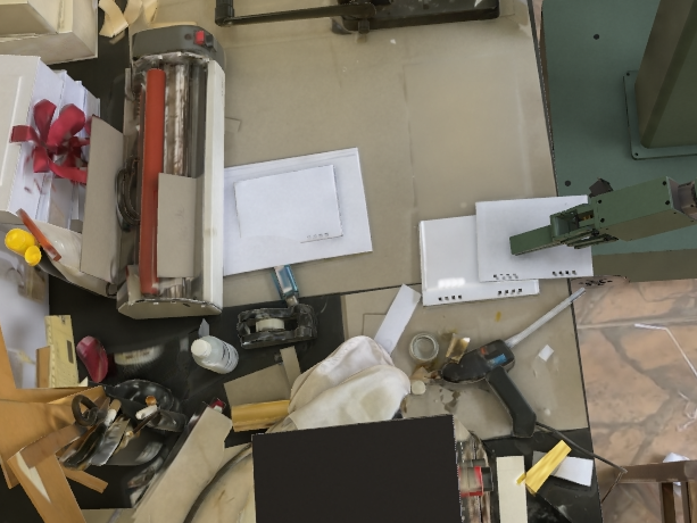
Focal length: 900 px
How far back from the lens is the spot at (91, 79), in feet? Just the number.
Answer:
4.5
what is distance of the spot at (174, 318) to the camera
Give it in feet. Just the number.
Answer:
4.1
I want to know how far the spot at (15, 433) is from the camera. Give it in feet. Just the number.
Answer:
3.0
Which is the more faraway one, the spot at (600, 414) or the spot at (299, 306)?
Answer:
spot at (600, 414)
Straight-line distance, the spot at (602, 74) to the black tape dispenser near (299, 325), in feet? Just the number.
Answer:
3.0
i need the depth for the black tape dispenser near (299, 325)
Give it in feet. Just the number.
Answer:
3.9
